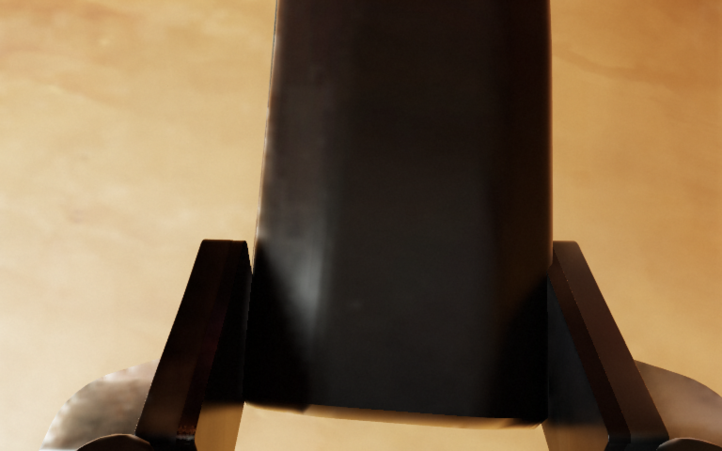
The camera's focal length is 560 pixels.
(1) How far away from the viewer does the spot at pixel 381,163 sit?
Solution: Looking through the camera, the spot at pixel 381,163 is about 8.8 cm away.
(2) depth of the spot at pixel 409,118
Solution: The depth of the spot at pixel 409,118 is 8.8 cm.
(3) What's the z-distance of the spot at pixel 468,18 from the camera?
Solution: The distance from the camera to the spot at pixel 468,18 is 9.0 cm.
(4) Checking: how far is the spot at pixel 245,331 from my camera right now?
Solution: The camera's distance to the spot at pixel 245,331 comes out to 9.5 cm.
